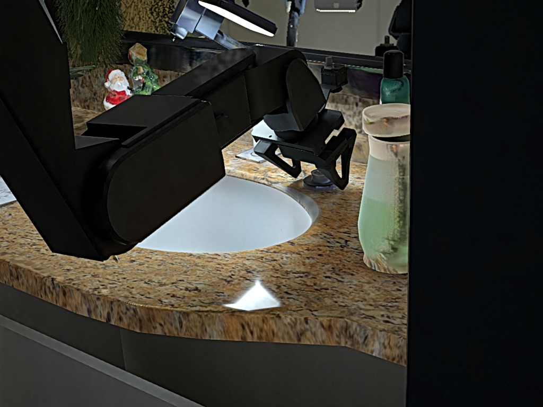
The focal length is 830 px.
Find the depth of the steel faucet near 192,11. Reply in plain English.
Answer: From the viewpoint of this photo, the steel faucet near 192,11 is 107.8 cm away.
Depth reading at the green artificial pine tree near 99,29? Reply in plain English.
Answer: The z-distance from the camera to the green artificial pine tree near 99,29 is 126.5 cm.
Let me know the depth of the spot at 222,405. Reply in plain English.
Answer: In this image, the depth of the spot at 222,405 is roughly 154.9 cm.
